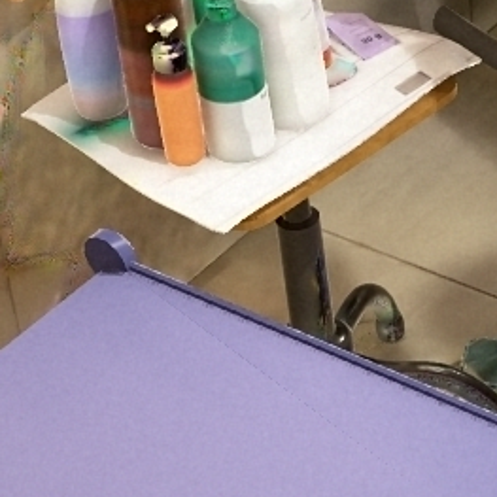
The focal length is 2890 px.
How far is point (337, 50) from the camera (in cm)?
348.7
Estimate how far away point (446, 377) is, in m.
3.62
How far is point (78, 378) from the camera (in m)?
2.01
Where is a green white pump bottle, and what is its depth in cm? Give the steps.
Location: (227, 127)
Endpoints: (222, 21), (244, 162)
Span in the image = sqrt((244 - 222)^2 + (162 - 21)^2) = 143 px
Physical span: about 17.0 cm
Depth = focal length * physical span / span in the image = 2890 * 17.0 / 143 = 343.6 cm
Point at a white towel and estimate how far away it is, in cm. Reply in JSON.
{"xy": [359, 84], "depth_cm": 341.7}
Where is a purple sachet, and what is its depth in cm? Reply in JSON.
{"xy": [358, 29], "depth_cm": 350.5}
